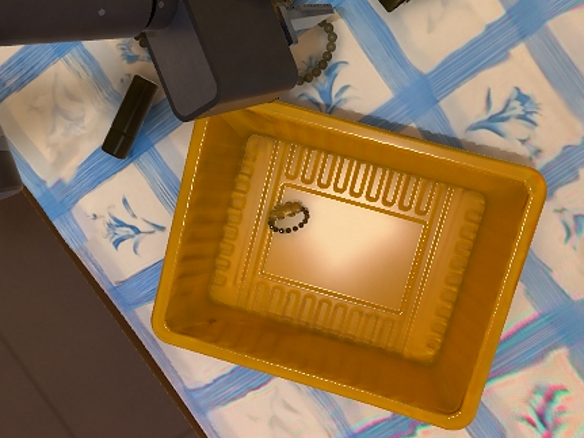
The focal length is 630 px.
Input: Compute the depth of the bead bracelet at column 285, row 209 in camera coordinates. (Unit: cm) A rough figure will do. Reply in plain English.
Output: Close to 55 centimeters.
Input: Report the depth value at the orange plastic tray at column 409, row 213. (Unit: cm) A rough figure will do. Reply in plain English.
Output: 55 centimeters.
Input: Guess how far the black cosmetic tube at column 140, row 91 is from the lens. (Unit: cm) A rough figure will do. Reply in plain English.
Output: It's 55 centimeters away.
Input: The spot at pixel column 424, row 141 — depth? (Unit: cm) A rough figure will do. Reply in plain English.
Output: It's 48 centimeters away.
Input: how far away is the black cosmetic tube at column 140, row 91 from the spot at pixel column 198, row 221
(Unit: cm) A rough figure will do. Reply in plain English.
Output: Just about 13 centimeters.
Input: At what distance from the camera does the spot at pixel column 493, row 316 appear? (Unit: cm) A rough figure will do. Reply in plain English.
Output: About 48 centimeters.
